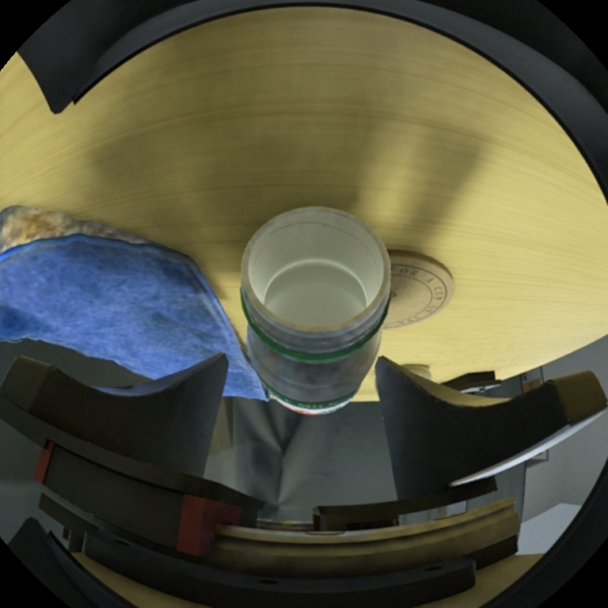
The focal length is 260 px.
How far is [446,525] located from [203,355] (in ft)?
0.813

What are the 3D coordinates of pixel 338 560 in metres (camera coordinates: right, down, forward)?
(0.004, 0.032, 0.022)

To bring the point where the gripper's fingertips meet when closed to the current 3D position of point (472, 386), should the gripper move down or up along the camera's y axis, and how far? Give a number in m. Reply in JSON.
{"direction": "down", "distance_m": 0.116}

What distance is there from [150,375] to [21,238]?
0.837ft

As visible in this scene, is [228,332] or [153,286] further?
[228,332]

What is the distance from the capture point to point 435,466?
0.069m

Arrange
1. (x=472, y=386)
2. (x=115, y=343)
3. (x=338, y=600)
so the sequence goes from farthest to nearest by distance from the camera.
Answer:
(x=472, y=386) > (x=115, y=343) > (x=338, y=600)

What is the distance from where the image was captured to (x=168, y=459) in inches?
2.98

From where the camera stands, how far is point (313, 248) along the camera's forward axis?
0.269ft

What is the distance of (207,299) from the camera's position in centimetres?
16.9

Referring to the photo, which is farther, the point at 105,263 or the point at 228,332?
the point at 228,332

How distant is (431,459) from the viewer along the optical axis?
0.072m

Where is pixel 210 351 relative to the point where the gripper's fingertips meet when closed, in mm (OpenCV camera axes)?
(-86, 18, 96)

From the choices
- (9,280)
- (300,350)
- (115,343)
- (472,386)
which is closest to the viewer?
(300,350)

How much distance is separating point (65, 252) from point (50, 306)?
5.4cm

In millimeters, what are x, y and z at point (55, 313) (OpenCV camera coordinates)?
(-164, 6, 119)

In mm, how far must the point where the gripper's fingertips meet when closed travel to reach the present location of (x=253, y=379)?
201

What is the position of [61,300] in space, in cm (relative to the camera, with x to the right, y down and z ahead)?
(-15.2, -0.2, 11.6)

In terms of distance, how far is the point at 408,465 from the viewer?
0.293 ft

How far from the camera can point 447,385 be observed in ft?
1.536

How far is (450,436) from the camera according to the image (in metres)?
0.063

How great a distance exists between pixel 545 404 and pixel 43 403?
95 mm

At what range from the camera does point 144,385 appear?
8.0cm

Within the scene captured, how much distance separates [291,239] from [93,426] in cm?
7.4

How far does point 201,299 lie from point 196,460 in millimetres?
105

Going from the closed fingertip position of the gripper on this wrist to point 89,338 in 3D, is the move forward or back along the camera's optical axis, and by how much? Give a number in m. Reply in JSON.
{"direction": "forward", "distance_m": 0.025}

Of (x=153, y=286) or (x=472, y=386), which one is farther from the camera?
(x=472, y=386)
